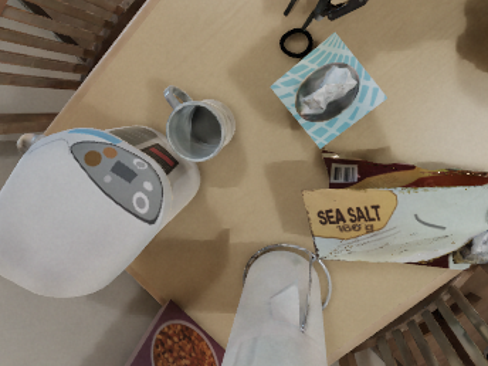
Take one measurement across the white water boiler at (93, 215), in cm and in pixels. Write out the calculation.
True span ~ 21.9 cm
Endpoints: (17, 142), (136, 256)
Span in the image = sqrt((136 - 17)**2 + (256 - 142)**2) = 165 px
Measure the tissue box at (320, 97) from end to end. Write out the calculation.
True span ~ 11.1 cm
Endpoints: (295, 118), (361, 64)
Span in the image = sqrt((361 - 295)**2 + (118 - 64)**2) = 85 px
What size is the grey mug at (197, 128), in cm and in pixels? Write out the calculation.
True span ~ 10.8 cm
Endpoints: (168, 118), (230, 140)
Span in the image = sqrt((230 - 168)**2 + (140 - 118)**2) = 66 px
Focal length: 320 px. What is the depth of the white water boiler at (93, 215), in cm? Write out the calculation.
Distance from the camera = focal length * true span / span in the image = 320 * 21.9 / 165 = 42.5 cm
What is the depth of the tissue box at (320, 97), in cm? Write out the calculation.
Distance from the camera = focal length * true span / span in the image = 320 * 11.1 / 85 = 41.8 cm
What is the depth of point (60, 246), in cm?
40.2
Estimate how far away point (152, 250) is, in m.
0.668
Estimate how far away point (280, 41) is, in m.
0.551
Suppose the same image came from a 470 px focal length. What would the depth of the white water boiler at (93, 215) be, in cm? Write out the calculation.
Distance from the camera = focal length * true span / span in the image = 470 * 21.9 / 165 = 62.4 cm
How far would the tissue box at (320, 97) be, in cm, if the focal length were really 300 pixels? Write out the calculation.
Distance from the camera = focal length * true span / span in the image = 300 * 11.1 / 85 = 39.2 cm
